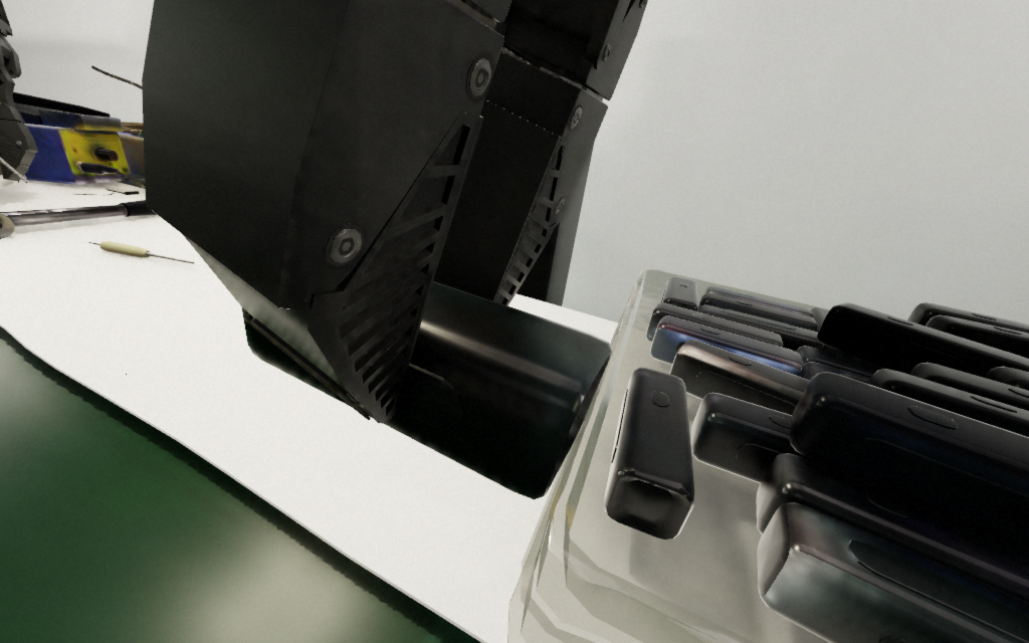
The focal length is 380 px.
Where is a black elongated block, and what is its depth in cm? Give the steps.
Position in the image: (924, 437)
Edges: (903, 499), (942, 408)
Span in pixels = sqrt((942 - 903)^2 + (499 - 408)^2) = 99 px
True span: about 3.8 cm
Distance from the camera = focal length * true span / span in pixels = 380 * 3.8 / 99 = 14.6 cm
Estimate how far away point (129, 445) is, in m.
0.203
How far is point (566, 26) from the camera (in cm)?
7.6
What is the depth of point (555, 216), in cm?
11.2
